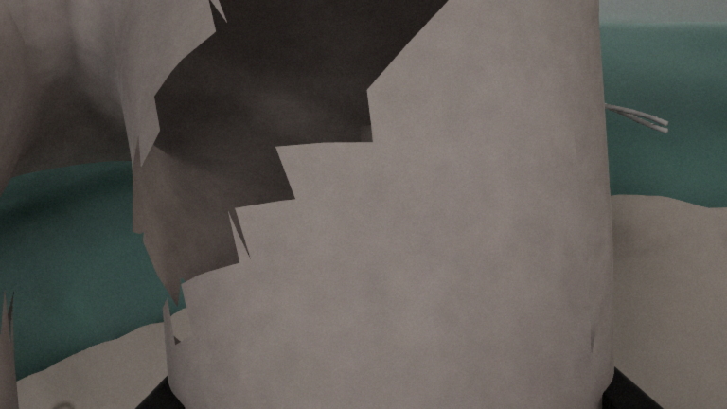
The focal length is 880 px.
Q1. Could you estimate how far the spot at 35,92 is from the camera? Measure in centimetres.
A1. Approximately 11.8 centimeters

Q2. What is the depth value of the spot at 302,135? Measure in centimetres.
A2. Approximately 18.9 centimeters

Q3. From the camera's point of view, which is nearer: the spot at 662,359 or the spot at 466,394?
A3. The spot at 466,394

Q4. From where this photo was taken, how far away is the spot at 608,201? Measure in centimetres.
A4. Approximately 10.8 centimeters

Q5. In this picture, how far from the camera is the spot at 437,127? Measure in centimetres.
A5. Approximately 9.3 centimeters

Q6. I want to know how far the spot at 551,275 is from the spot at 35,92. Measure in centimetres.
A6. Approximately 7.2 centimeters

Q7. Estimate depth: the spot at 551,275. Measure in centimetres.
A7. Approximately 9.7 centimeters

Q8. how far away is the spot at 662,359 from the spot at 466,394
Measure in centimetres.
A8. Approximately 26.6 centimeters

